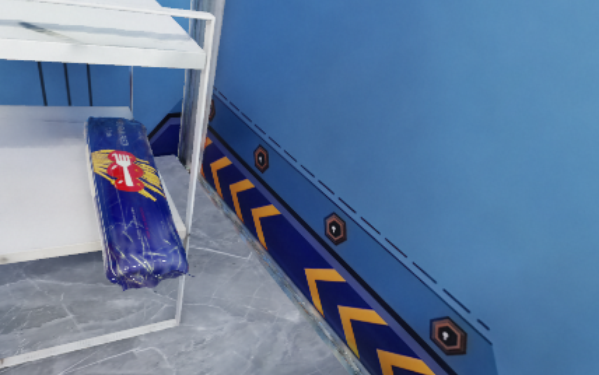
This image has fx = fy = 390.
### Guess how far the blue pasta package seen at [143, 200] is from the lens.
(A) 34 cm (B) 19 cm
A

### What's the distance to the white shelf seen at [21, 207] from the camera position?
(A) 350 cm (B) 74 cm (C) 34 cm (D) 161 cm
C

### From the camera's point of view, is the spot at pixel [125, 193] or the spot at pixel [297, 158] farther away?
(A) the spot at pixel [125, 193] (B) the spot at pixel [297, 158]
B

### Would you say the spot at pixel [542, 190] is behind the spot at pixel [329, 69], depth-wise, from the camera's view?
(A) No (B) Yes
A

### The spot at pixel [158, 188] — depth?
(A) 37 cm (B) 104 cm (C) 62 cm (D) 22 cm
A

